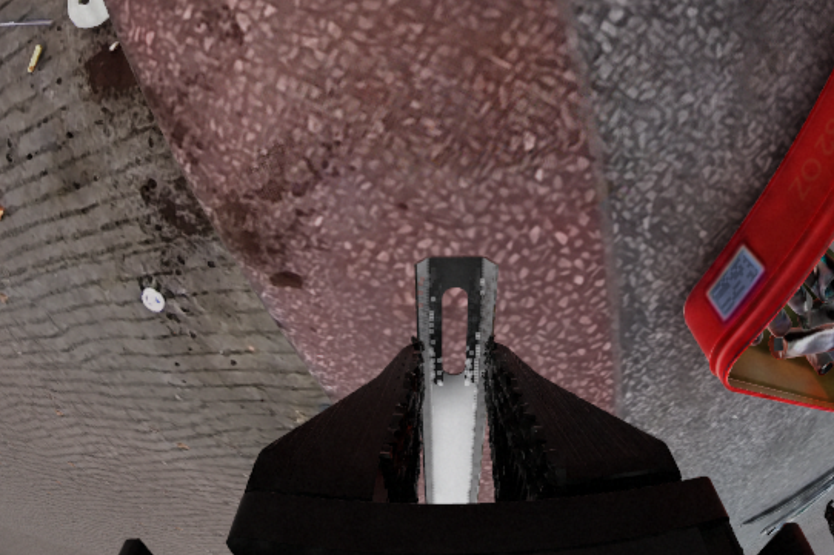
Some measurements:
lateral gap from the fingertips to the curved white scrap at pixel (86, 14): left 0.314 m
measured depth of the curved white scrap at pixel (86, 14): 0.280 m
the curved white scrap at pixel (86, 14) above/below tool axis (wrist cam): up 0.159 m
